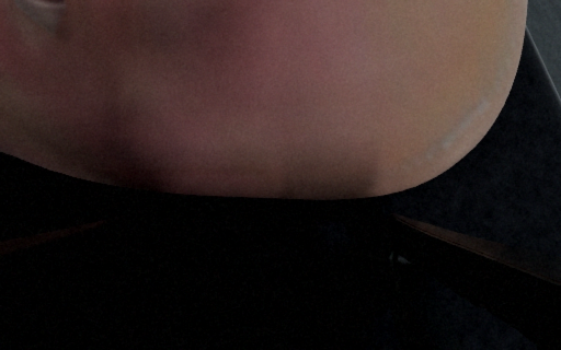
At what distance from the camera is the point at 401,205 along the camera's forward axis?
107 millimetres

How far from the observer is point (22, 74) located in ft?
0.215

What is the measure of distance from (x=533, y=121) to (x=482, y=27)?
61mm

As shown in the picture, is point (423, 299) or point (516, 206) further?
point (516, 206)

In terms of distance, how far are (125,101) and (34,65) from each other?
0.019m

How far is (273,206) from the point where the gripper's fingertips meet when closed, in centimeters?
1.0

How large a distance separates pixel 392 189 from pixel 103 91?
7.6 cm

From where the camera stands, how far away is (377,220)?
0.350 feet

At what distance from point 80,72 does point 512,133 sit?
12.7cm

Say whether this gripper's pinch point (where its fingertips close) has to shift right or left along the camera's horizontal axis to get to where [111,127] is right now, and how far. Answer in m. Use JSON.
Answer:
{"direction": "left", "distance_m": 0.030}

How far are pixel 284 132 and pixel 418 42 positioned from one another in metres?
0.032

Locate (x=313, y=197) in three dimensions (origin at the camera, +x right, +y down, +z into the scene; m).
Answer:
(0.010, 0.006, 0.094)

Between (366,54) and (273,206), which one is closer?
(366,54)

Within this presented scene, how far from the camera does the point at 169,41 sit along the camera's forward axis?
0.059 metres

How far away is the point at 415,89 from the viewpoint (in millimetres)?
69

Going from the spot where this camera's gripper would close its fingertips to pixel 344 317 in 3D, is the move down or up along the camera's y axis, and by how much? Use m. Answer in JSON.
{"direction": "down", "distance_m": 0.027}

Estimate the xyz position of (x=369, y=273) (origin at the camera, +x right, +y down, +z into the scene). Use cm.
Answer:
(2.9, 3.2, 10.5)

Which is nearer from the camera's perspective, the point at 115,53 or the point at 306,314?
the point at 115,53

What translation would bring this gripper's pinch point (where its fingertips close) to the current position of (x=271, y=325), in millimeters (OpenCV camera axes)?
(3, 29, 3)

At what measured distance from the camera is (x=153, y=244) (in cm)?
10.3

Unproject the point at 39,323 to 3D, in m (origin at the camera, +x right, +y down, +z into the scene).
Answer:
(-0.074, 0.046, 0.100)

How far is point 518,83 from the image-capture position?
0.113 meters

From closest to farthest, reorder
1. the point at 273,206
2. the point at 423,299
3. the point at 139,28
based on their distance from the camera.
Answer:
the point at 139,28 < the point at 423,299 < the point at 273,206

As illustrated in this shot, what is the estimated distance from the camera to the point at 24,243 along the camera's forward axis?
6.1 centimetres

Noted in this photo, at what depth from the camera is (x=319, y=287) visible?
0.104m

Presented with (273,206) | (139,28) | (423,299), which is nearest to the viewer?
(139,28)

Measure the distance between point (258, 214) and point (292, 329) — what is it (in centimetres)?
3.8
